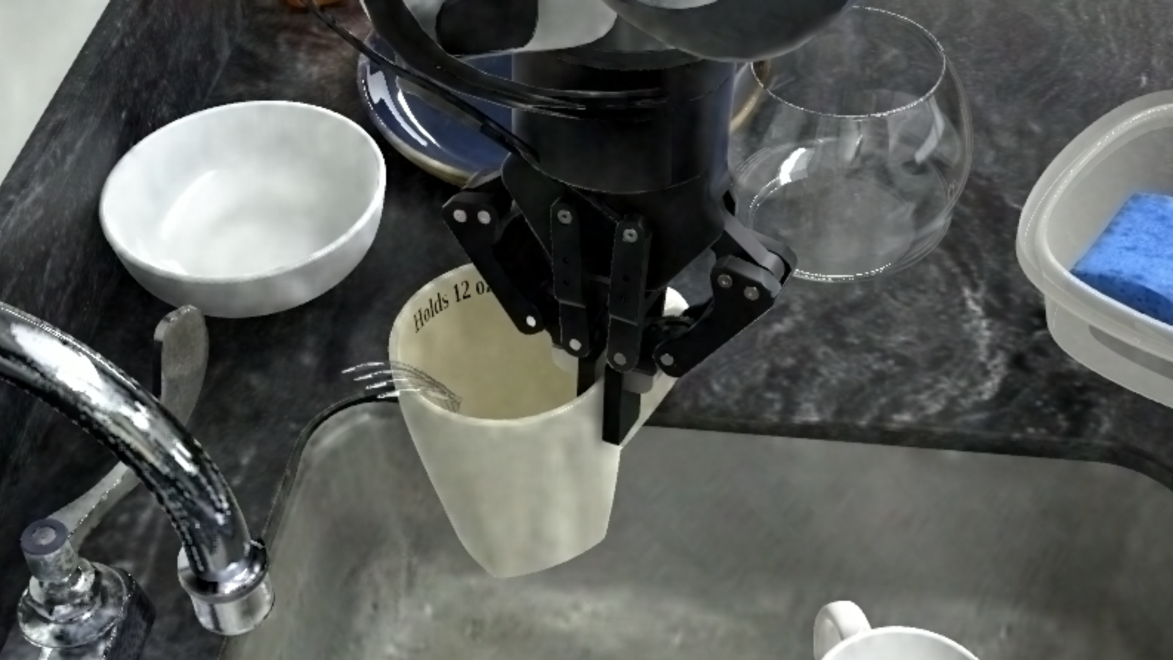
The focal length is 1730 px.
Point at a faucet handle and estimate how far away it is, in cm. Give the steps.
Pixel: (45, 548)
Endpoints: (28, 565), (122, 498)
Size in the image = √((122 - 28)² + (565 - 498)²) = 115 px
Actual size ≈ 4.7 cm
Distance = focal length · actual size / size in the image = 1730 · 4.7 / 115 = 70.7 cm
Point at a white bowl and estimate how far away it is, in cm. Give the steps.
Pixel: (317, 193)
Endpoints: (99, 209), (381, 209)
Size in the image = 381 - 99 = 282 px
Actual size ≈ 13.7 cm
Distance = focal length · actual size / size in the image = 1730 · 13.7 / 282 = 84.0 cm
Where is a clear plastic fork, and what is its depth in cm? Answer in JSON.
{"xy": [391, 369], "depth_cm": 62.5}
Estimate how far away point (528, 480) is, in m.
0.665
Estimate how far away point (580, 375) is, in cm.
65.1
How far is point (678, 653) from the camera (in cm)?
86.0
